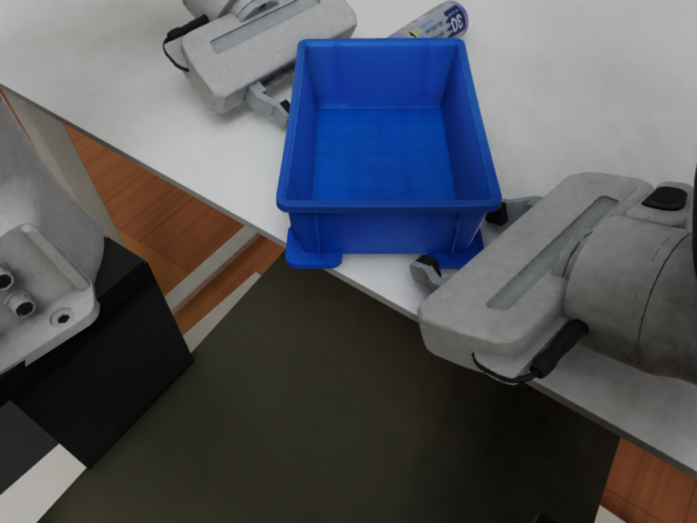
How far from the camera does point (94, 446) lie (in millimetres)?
504

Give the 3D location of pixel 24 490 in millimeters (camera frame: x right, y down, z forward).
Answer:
(-533, 377, 890)

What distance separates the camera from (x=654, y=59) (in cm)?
64.0

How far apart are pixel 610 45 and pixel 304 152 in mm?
435

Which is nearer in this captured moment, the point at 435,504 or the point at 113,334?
the point at 113,334

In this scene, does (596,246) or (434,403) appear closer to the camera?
(596,246)

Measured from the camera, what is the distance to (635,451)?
1.11m

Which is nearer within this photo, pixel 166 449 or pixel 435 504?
pixel 435 504

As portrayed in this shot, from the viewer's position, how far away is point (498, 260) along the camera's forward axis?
37.2 centimetres

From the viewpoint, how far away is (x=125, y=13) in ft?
2.40

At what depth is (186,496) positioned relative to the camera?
0.50 meters

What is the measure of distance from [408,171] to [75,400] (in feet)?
1.17

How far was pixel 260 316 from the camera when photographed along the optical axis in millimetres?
623

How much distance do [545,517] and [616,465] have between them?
0.94 metres

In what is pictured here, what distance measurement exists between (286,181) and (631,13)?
0.58 metres

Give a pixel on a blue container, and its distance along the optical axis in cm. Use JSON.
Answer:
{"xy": [364, 135], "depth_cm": 55.0}

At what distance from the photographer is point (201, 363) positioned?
0.58 m

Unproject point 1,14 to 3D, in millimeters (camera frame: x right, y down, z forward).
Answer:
(-471, -335, 734)
